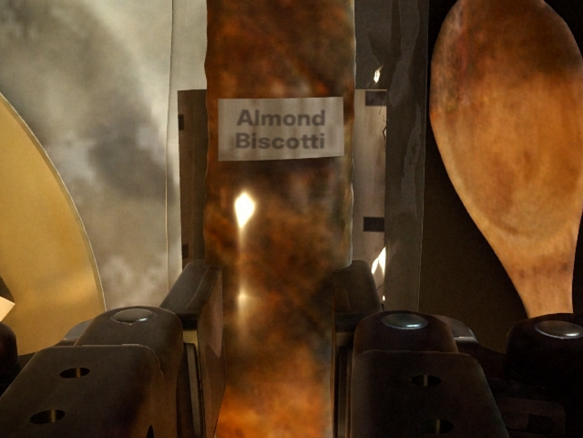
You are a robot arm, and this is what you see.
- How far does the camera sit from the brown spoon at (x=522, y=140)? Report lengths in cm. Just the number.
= 23.8
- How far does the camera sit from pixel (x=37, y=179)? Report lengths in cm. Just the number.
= 17.4
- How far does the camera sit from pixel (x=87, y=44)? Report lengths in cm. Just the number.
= 20.6
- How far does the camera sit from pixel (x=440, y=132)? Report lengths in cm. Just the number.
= 23.0
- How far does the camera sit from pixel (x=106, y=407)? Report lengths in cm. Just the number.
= 6.0
